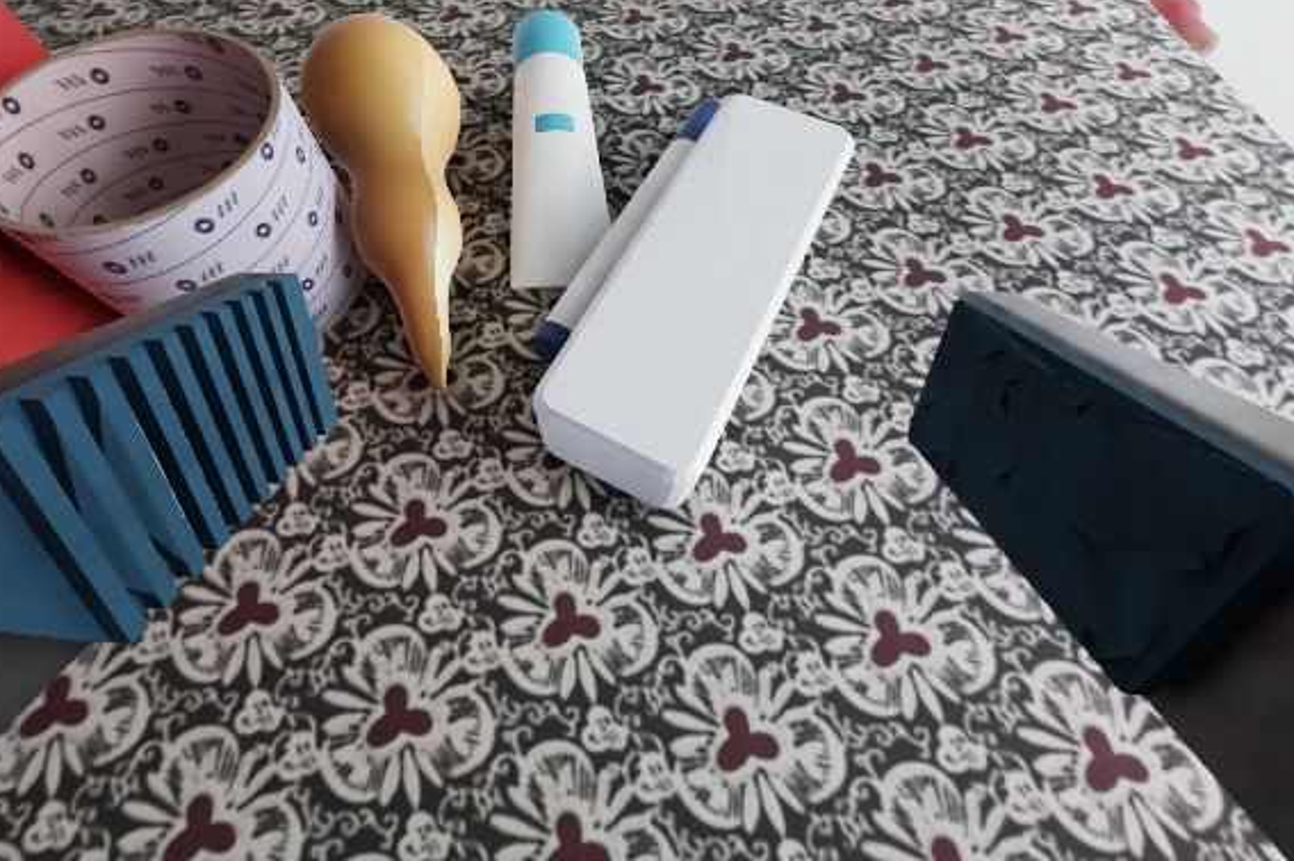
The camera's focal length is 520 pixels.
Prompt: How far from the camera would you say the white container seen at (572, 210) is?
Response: 18.4 cm

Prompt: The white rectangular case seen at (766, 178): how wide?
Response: 4.6 cm

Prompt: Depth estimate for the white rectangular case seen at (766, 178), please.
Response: 16.6 cm

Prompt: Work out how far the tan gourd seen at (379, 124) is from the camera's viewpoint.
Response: 16.3 cm

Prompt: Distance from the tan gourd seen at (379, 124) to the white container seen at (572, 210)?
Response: 6.6 cm

